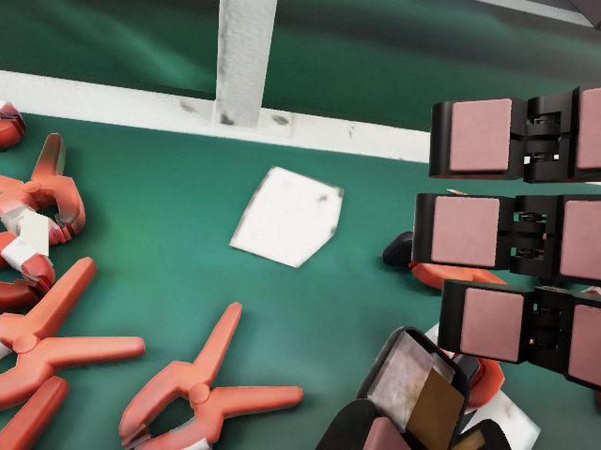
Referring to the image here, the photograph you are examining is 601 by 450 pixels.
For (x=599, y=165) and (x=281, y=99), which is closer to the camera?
(x=599, y=165)

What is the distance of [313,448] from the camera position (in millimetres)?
189

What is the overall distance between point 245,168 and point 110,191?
3.72 inches

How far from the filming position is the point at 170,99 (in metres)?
0.317

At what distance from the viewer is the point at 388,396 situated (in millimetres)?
118

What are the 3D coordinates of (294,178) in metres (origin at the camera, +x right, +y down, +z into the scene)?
(-0.005, -0.036, 0.290)

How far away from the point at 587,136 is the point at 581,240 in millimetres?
31

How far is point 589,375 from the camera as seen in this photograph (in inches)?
4.54

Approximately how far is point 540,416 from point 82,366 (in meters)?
0.259

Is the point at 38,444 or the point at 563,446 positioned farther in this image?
the point at 563,446

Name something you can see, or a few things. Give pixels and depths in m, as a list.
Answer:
- white paper slip (295,214): 0.270 m
- white upright post (244,37): 0.250 m

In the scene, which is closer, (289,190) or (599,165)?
(599,165)

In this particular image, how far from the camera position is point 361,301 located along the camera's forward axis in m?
0.242

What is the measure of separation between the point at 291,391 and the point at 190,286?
0.086m

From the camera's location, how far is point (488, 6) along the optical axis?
0.592m

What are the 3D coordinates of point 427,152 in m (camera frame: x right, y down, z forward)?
(0.118, -0.068, 0.345)

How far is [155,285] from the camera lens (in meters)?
0.222

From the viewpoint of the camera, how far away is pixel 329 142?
326 millimetres
